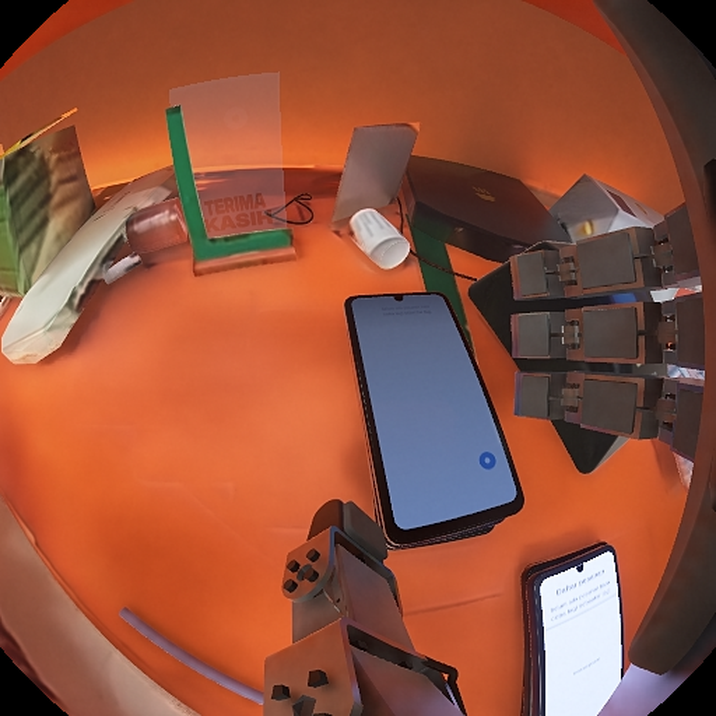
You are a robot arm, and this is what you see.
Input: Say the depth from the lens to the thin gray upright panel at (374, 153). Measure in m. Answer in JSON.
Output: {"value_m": 0.284}
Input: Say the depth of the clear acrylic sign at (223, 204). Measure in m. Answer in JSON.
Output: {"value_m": 0.253}
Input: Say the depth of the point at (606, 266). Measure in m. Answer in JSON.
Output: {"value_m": 0.106}
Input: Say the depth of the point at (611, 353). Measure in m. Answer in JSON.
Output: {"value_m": 0.109}
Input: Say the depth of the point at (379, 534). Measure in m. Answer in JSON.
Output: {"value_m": 0.106}
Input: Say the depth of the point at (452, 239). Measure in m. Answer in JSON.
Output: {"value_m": 0.338}
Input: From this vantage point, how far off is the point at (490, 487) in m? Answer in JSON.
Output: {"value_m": 0.153}
